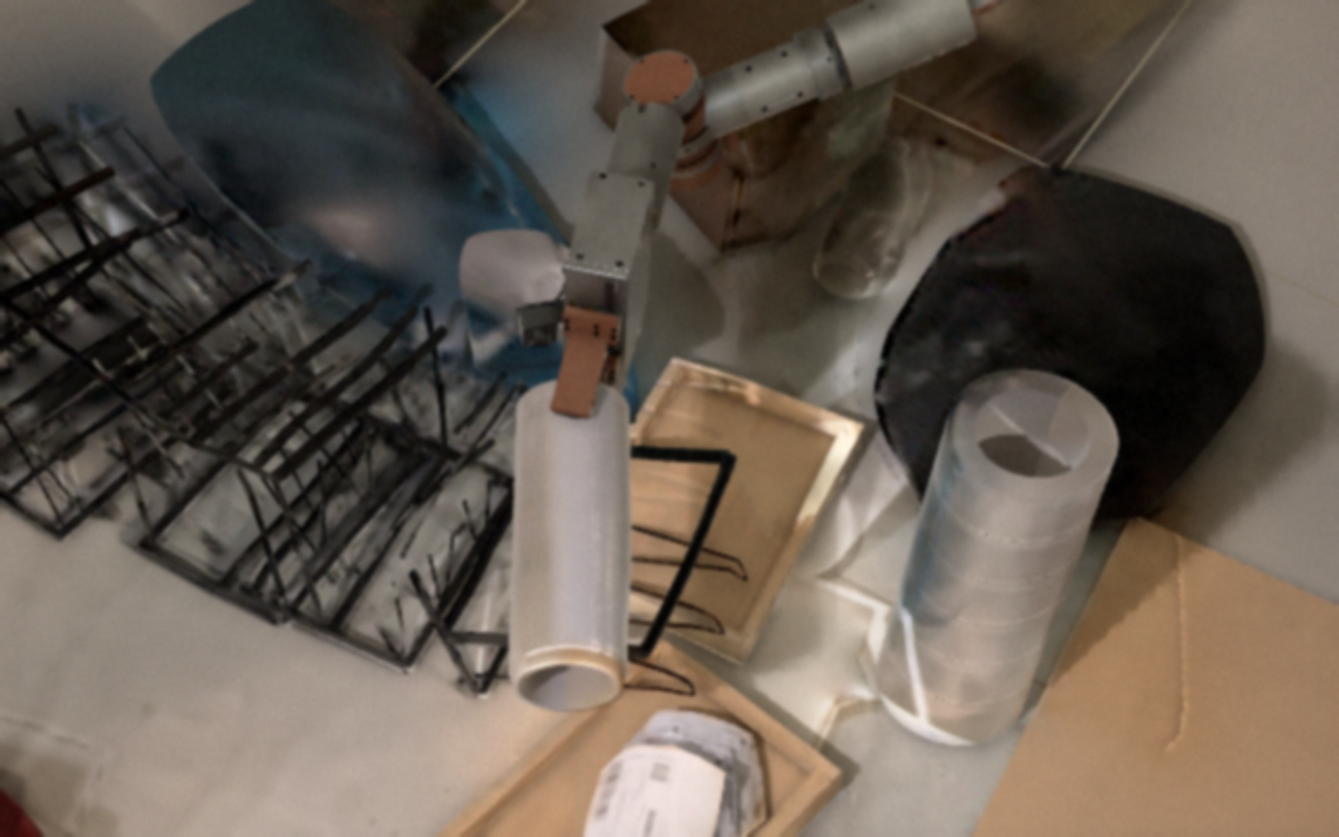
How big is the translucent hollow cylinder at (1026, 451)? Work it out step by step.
True size ~ 12.3 cm
Edge pixels: (998, 537), (1052, 374)
Size in pixels = sqrt((1052 - 998)**2 + (537 - 374)**2) = 172 px
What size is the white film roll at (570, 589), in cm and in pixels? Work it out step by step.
True size ~ 19.4 cm
Edge pixels: (566, 710), (576, 418)
Size in pixels = sqrt((576 - 566)**2 + (710 - 418)**2) = 292 px
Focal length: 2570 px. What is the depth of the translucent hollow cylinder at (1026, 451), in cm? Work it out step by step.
Distance from the camera = focal length * true size / size in pixels = 2570 * 12.3 / 172 = 183.8 cm
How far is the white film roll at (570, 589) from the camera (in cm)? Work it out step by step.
Distance from the camera = focal length * true size / size in pixels = 2570 * 19.4 / 292 = 170.7 cm
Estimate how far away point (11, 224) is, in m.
2.048
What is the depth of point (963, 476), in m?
1.709
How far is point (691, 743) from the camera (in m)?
1.847
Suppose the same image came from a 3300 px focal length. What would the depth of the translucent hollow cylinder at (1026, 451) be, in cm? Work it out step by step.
Distance from the camera = focal length * true size / size in pixels = 3300 * 12.3 / 172 = 236.0 cm
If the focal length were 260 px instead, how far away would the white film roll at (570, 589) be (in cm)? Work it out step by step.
Distance from the camera = focal length * true size / size in pixels = 260 * 19.4 / 292 = 17.3 cm
